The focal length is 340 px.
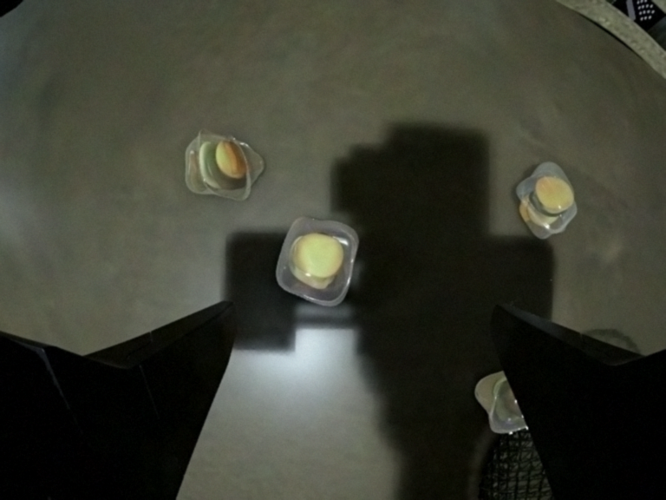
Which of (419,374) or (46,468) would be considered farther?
(419,374)

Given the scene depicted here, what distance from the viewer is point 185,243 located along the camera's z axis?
19.8cm

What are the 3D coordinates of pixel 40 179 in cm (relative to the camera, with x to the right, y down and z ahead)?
(-24.2, -5.8, 20.4)

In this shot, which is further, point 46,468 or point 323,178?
point 323,178

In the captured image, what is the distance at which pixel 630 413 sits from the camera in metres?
0.044

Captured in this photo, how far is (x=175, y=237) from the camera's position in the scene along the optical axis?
19.9 cm

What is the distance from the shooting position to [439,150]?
0.656ft

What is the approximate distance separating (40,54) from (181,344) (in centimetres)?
37.3

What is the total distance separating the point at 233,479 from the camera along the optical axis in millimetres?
187

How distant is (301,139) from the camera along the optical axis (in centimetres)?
20.2

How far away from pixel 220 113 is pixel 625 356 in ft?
0.771

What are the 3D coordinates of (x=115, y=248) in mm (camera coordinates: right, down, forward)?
(-147, -1, 199)

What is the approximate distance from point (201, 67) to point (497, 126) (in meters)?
0.210

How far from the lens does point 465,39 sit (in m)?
0.206

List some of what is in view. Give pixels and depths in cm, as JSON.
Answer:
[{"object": "black basket", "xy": [486, 478], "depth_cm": 17.2}, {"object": "clear plastic food container", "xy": [323, 255], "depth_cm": 16.6}]

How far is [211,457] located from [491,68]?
333mm

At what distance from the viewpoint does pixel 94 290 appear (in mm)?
197

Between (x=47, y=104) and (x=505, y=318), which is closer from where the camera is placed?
(x=505, y=318)
